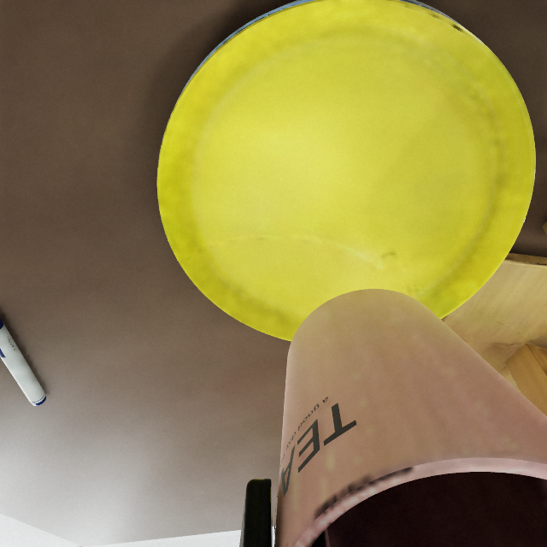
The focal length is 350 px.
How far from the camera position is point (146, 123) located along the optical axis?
0.636 feet

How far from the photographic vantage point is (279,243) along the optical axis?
20.7 cm

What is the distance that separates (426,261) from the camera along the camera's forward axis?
8.03 inches

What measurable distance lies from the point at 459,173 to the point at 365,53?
72mm

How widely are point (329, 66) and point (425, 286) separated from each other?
135mm

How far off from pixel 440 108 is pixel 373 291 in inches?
3.39

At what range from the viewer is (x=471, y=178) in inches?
6.73

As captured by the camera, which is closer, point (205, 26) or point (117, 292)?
point (205, 26)

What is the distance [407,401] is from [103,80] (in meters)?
0.203

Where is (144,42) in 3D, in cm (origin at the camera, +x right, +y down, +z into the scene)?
(-6.2, -11.2, 17.0)

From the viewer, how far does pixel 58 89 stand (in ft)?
0.610

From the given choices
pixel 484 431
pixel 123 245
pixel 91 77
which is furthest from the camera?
pixel 123 245

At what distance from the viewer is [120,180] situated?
216 millimetres

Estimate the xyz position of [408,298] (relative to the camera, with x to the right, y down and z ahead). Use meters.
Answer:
(0.057, 0.011, 0.147)

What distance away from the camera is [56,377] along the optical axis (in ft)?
1.158

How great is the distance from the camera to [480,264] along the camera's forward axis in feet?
0.626

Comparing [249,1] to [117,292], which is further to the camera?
[117,292]

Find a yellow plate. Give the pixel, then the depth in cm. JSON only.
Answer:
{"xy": [409, 131], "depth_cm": 16.1}
